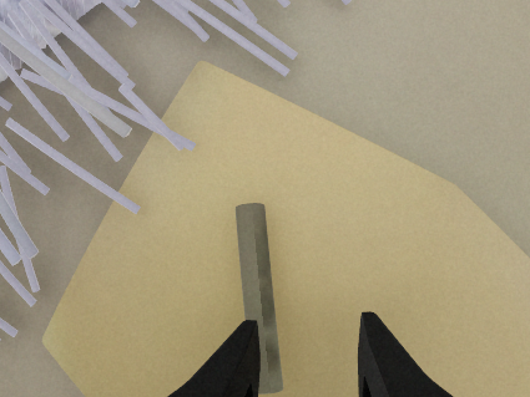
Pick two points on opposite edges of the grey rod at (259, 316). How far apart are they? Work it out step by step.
True span ≈ 4.9 cm
Opposite edges: (248, 203), (268, 393)
Span in the image = √((268 − 248)² + (393 − 203)²) = 191 px
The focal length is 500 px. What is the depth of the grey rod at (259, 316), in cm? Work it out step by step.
Distance = focal length × true span / span in the image = 500 × 4.9 / 191 = 12.8 cm
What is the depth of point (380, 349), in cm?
8.5
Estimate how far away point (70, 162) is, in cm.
12.4
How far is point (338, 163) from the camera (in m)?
0.138
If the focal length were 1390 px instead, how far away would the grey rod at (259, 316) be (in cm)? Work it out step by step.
Distance = focal length × true span / span in the image = 1390 × 4.9 / 191 = 35.7 cm
